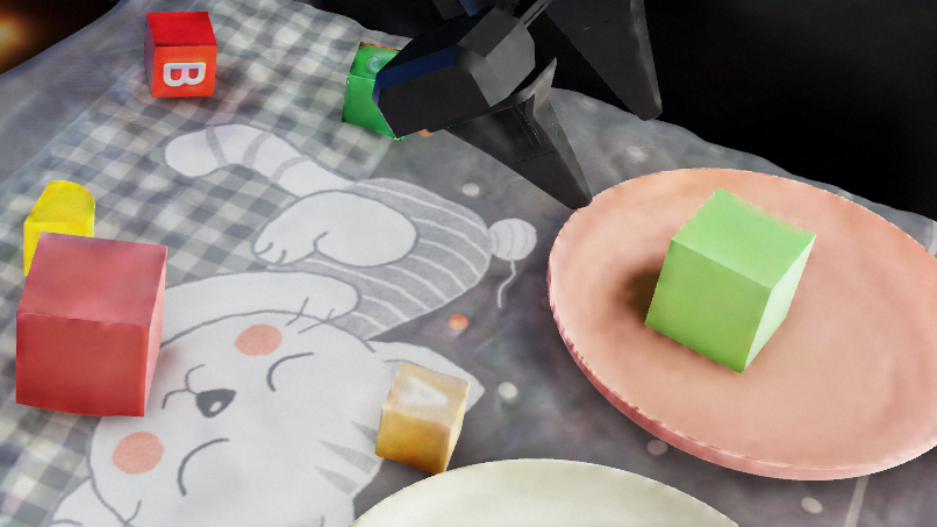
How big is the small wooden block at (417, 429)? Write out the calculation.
True size ≈ 3.8 cm
Endpoints: (407, 464), (436, 371)
Size in pixels = √((436 − 407)² + (464 − 371)²) = 97 px
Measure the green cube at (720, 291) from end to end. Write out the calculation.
True size ≈ 7.0 cm
Endpoints: (693, 348), (762, 208)
Size in pixels = √((762 − 693)² + (348 − 208)²) = 156 px
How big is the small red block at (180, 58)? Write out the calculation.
True size ≈ 4.2 cm
Endpoints: (180, 11), (180, 96)
Size in pixels = 96 − 11 = 85 px
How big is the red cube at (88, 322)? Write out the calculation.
True size ≈ 7.0 cm
Endpoints: (78, 413), (99, 238)
Size in pixels = √((99 − 78)² + (413 − 238)²) = 176 px
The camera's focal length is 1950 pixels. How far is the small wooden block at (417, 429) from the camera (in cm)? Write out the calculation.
Depth = focal length × true size ÷ size in pixels = 1950 × 3.8 ÷ 97 = 76.4 cm
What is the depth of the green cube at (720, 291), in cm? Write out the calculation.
Depth = focal length × true size ÷ size in pixels = 1950 × 7.0 ÷ 156 = 87.5 cm
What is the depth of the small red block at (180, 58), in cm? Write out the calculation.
Depth = focal length × true size ÷ size in pixels = 1950 × 4.2 ÷ 85 = 96.4 cm
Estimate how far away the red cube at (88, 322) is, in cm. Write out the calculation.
Depth = focal length × true size ÷ size in pixels = 1950 × 7.0 ÷ 176 = 77.6 cm
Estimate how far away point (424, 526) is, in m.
0.740
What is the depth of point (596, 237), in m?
0.901
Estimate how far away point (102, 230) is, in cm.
86.0
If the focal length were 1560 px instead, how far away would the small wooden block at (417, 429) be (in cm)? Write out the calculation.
Depth = focal length × true size ÷ size in pixels = 1560 × 3.8 ÷ 97 = 61.1 cm
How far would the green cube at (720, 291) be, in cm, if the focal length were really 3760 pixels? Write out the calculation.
Depth = focal length × true size ÷ size in pixels = 3760 × 7.0 ÷ 156 = 168.7 cm
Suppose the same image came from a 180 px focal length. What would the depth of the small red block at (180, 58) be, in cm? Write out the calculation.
Depth = focal length × true size ÷ size in pixels = 180 × 4.2 ÷ 85 = 8.9 cm
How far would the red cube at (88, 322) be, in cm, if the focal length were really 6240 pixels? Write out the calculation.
Depth = focal length × true size ÷ size in pixels = 6240 × 7.0 ÷ 176 = 248.2 cm
